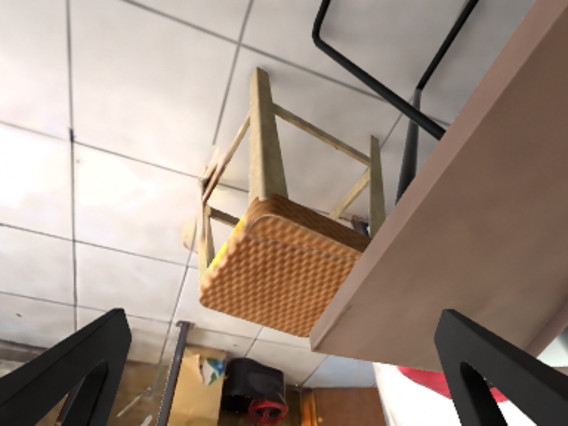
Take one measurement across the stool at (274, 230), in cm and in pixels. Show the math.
True size: about 45.0 cm
Edge pixels: (231, 316), (325, 133)
Size in the image = sqrt((325 - 231)^2 + (316 - 133)^2) = 206 px
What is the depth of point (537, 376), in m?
0.067
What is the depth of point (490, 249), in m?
0.179
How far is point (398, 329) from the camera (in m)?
0.228
